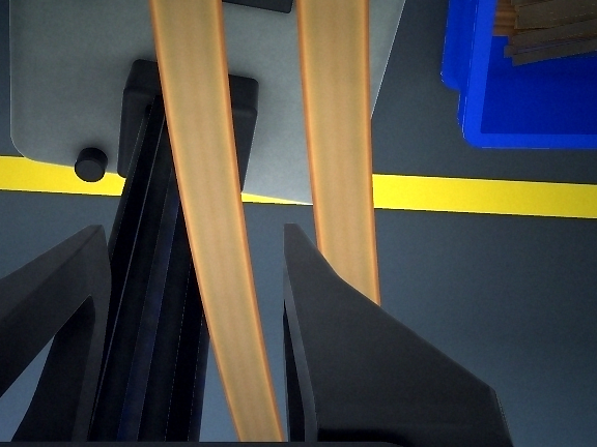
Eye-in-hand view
[INFO] the point at <167, 365> or the point at <230, 309> farther away: point at <167, 365>
[INFO] the point at <593, 5> or the brown stick at pixel <214, 231> in front: brown stick at pixel <214, 231>
[INFO] the point at <502, 66> depth from viewpoint (centimetres): 123.3
[INFO] distance camera to the point at <555, 17> (centimetres): 109.3
[INFO] the point at <560, 21> depth value (centimetres): 109.9
[INFO] depth reading for the point at <561, 138> (centimetres): 107.3
[INFO] distance the brown stick at pixel <214, 231> to the point at <167, 365> (centimetres): 41.4
